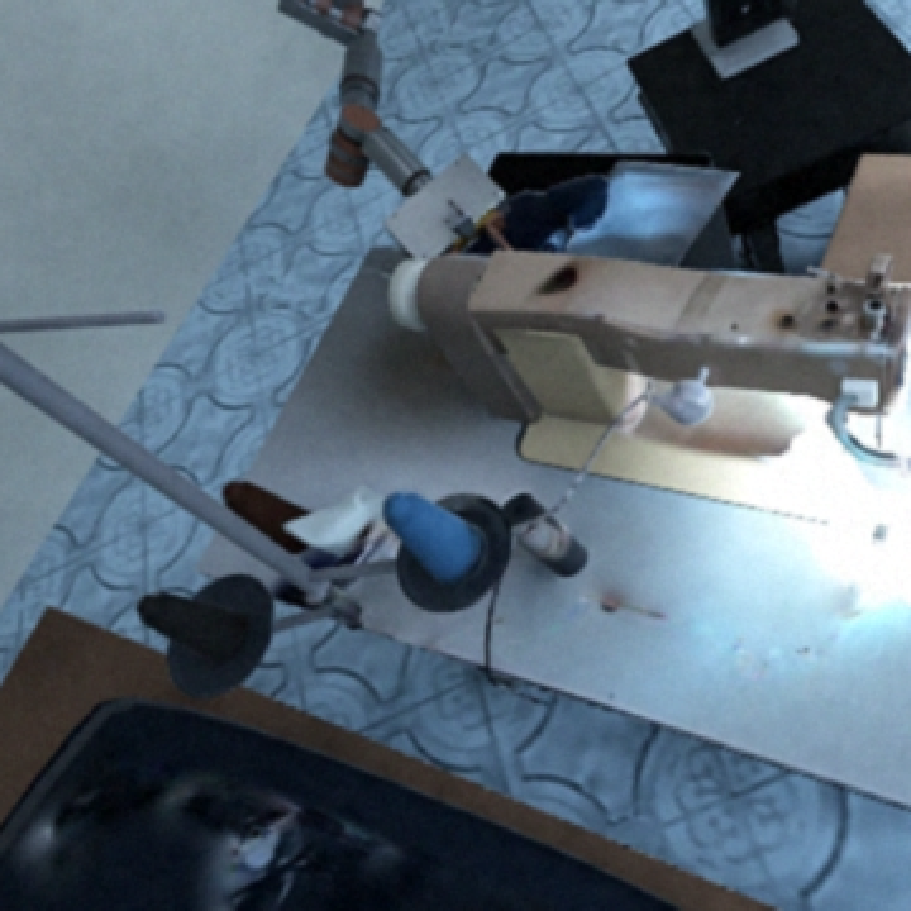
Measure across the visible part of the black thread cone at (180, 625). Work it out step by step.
True size ≈ 11.8 cm
Endpoints: (139, 615), (245, 641)
Apparent size = sqrt((245 - 139)^2 + (641 - 615)^2) = 109 px
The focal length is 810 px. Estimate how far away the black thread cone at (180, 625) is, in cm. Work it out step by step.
Depth = focal length * true size / apparent size = 810 * 11.8 / 109 = 87.7 cm
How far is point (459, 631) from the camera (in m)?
0.87
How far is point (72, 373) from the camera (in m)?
2.23
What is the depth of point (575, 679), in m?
0.81
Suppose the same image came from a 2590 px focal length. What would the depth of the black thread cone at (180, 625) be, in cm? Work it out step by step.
Depth = focal length * true size / apparent size = 2590 * 11.8 / 109 = 280.4 cm
